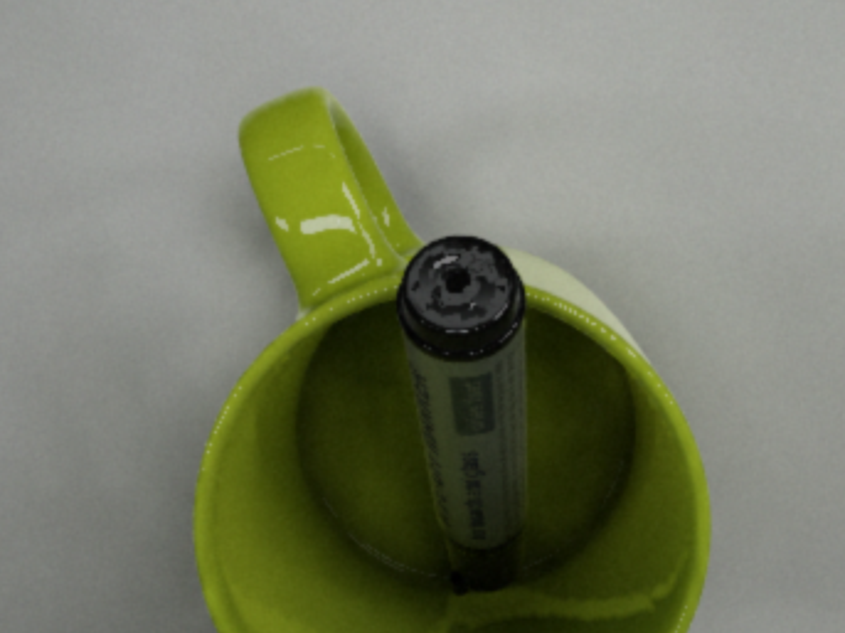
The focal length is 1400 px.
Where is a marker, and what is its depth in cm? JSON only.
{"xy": [474, 289], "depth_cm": 20.0}
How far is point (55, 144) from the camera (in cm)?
31.1
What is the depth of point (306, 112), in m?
0.240
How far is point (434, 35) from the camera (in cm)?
30.8
